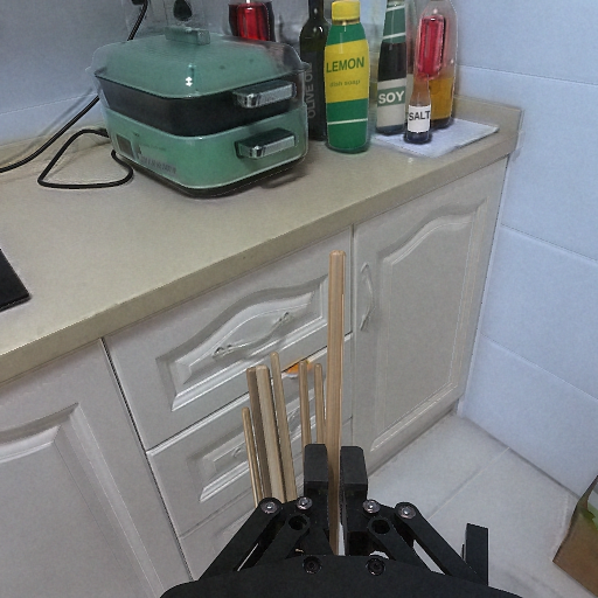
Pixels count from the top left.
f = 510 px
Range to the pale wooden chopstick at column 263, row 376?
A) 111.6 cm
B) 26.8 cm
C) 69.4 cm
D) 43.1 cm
B
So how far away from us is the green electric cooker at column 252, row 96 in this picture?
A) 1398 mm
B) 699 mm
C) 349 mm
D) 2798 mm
B
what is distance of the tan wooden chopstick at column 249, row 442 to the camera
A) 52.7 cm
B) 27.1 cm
B
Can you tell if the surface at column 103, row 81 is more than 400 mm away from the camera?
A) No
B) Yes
B
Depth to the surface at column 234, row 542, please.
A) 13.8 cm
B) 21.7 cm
A
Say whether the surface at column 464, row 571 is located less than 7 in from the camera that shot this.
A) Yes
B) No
A
